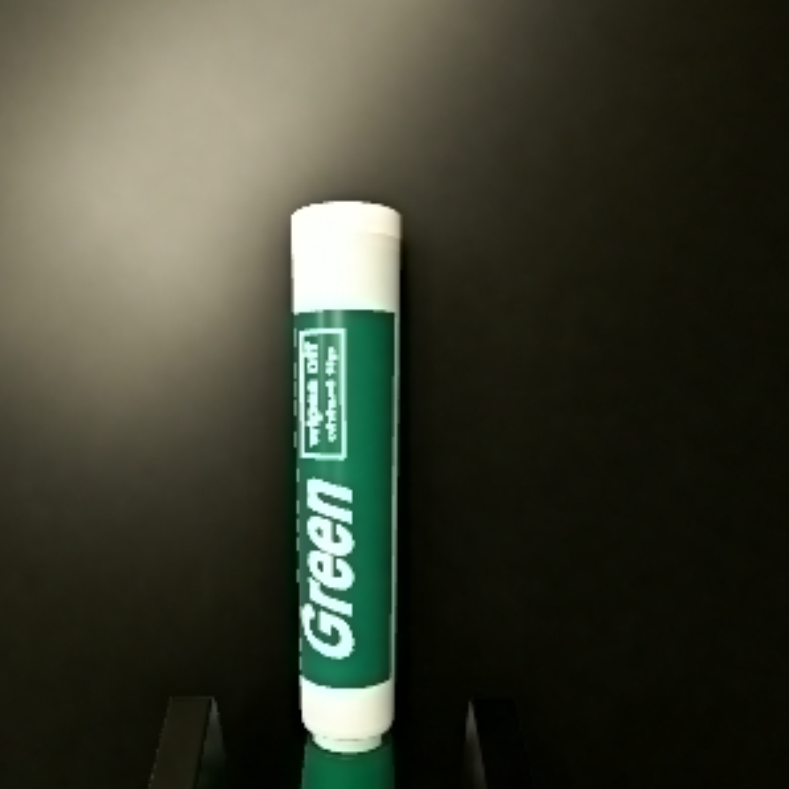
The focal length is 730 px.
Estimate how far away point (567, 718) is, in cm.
14.6
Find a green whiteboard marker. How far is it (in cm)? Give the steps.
Pixel: (334, 538)
Edges: (345, 201), (345, 751)
Size in pixels = 751 - 201 = 550 px
True size: about 9.2 cm
Distance from the camera = focal length * true size / size in pixels = 730 * 9.2 / 550 = 12.2 cm
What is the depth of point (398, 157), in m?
0.131
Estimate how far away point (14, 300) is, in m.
0.135
